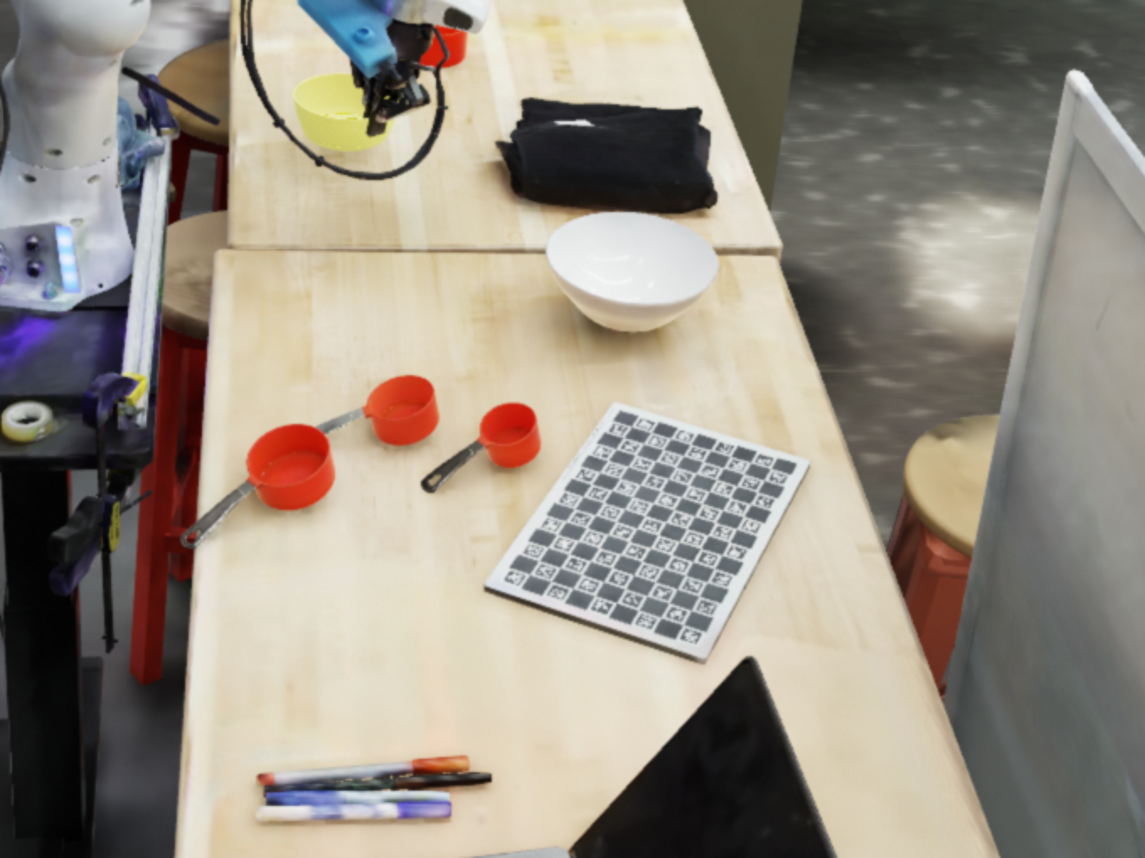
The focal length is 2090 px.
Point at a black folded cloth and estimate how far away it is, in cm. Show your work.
Location: (569, 164)
Edges: (500, 150), (708, 161)
Apparent size = √((708 − 500)² + (161 − 150)²) = 208 px
True size ≈ 23.9 cm
Depth = focal length × true size / apparent size = 2090 × 23.9 / 208 = 240.1 cm
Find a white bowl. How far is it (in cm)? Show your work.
Location: (618, 288)
Edges: (550, 272), (717, 272)
Apparent size = 717 − 550 = 167 px
True size ≈ 17.1 cm
Depth = focal length × true size / apparent size = 2090 × 17.1 / 167 = 214.0 cm
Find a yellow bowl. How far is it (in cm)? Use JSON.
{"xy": [335, 110], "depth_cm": 241.3}
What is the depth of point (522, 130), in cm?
241.0
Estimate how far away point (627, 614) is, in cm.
174.8
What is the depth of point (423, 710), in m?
1.633
